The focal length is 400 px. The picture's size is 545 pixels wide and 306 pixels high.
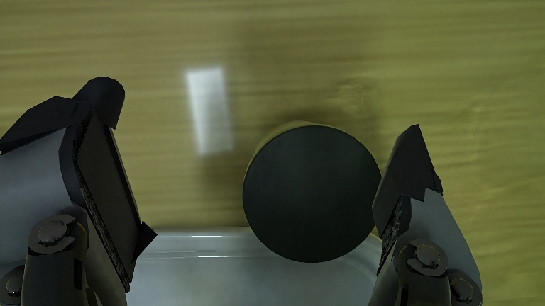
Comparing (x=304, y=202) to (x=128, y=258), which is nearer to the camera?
(x=128, y=258)

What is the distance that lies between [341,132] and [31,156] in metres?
0.120

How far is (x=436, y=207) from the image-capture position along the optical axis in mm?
104

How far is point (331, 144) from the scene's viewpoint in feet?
0.565

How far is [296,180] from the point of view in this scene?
17.4 centimetres

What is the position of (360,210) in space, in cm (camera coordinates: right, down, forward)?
(3.9, 2.5, 17.7)

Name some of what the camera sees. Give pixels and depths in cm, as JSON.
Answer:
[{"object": "black sample jar", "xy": [326, 202], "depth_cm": 17.6}]

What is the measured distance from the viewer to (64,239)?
0.075 meters

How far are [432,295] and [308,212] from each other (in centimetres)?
10.1

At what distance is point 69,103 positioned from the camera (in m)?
0.091

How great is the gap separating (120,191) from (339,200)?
97mm

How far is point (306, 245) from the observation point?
17.9 cm

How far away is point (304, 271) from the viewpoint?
24.6 cm

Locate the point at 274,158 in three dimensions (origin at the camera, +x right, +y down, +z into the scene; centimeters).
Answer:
(0.1, 0.2, 17.2)

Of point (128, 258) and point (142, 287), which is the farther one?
point (142, 287)

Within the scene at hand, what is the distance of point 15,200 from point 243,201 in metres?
0.104

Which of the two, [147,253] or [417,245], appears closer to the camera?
[417,245]

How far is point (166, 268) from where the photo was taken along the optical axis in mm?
243
